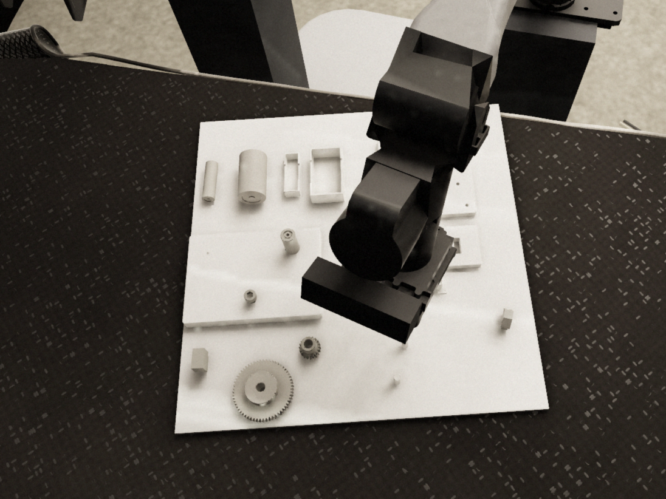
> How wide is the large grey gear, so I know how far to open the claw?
roughly 2.5 in
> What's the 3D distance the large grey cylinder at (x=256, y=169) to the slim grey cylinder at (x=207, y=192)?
roughly 2.6 in
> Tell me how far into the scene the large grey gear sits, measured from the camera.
27.0 in, roughly.
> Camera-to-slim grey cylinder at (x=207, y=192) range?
31.3 in.
